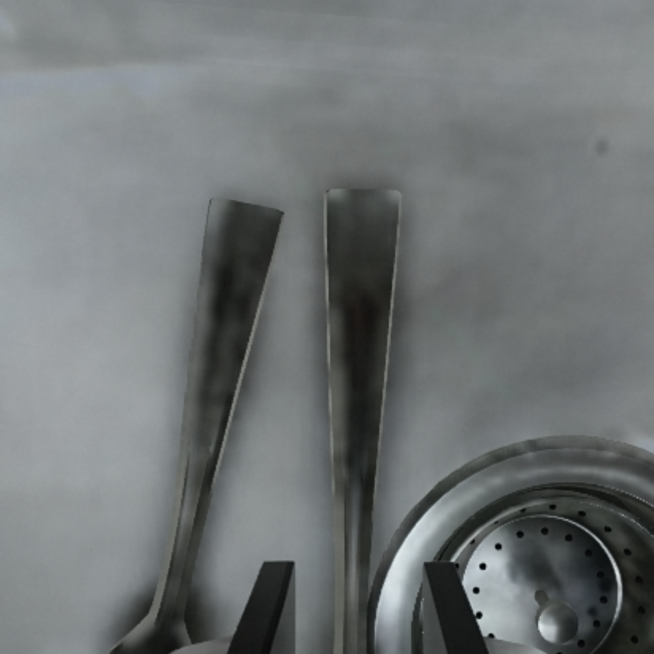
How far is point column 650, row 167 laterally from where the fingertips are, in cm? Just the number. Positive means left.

-7.7

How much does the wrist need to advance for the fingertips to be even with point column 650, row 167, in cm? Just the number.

2.6

